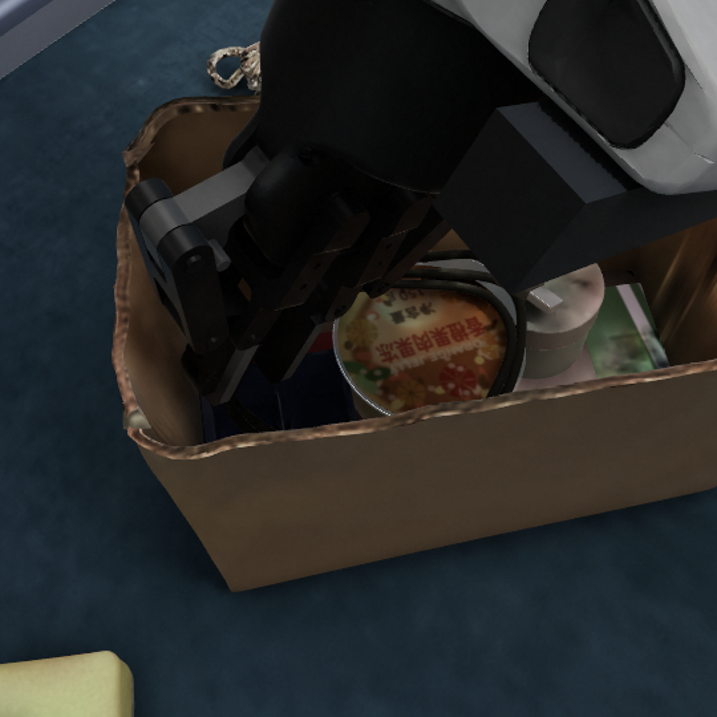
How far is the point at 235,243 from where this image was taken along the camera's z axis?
0.881 feet

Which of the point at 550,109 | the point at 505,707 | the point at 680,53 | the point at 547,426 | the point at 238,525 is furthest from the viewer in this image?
the point at 505,707

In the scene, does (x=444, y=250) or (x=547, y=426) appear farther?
(x=444, y=250)

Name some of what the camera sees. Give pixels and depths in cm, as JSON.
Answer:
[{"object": "black cable", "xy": [510, 369], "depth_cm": 37.1}]

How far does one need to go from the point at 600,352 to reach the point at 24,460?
0.286 meters

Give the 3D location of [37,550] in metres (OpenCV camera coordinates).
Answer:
(-0.147, 0.088, 0.405)

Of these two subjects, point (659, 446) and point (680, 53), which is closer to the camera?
point (680, 53)

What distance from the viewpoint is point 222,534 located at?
334mm

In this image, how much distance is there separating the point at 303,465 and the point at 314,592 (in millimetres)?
130

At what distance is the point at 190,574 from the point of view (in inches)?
15.64

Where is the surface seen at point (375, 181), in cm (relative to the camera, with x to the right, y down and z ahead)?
(0.5, -5.0, 24.9)

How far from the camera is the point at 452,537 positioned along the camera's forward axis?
1.271 ft

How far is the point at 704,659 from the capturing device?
37.3 cm

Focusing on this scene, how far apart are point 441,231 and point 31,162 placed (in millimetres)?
318

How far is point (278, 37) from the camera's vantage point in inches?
8.35

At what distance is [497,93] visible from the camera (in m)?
0.198

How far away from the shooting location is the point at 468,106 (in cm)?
19.9

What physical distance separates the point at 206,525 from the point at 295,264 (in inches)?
4.68
